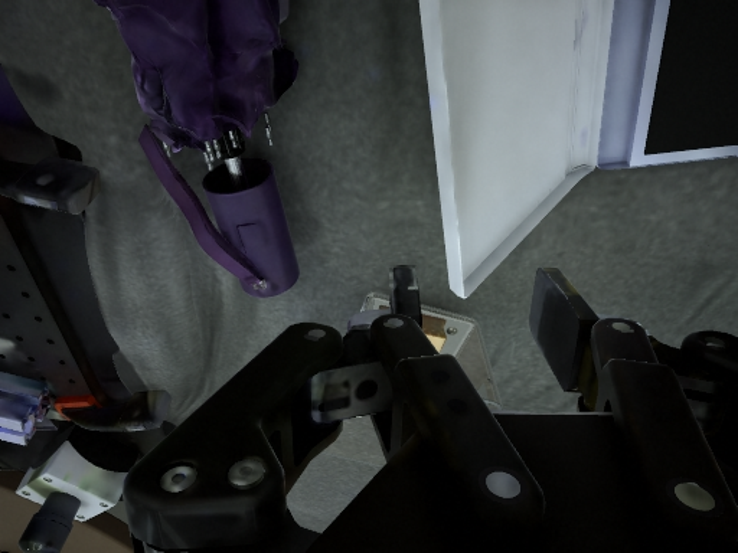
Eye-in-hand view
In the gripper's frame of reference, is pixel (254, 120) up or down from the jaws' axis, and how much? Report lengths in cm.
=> Up 4.4 cm.
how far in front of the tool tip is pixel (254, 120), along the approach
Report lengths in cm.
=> 9.8 cm.
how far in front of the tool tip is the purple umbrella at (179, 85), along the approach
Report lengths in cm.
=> 7.8 cm.
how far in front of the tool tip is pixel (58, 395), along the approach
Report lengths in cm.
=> 22.8 cm.
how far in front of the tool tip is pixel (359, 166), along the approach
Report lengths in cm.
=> 14.4 cm.
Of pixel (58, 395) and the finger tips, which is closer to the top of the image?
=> The finger tips.
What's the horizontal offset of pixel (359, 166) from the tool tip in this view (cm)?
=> Left 4.2 cm.
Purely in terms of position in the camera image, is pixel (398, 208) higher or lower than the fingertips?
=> Higher.
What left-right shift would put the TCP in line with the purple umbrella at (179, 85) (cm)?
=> Left 11.5 cm.
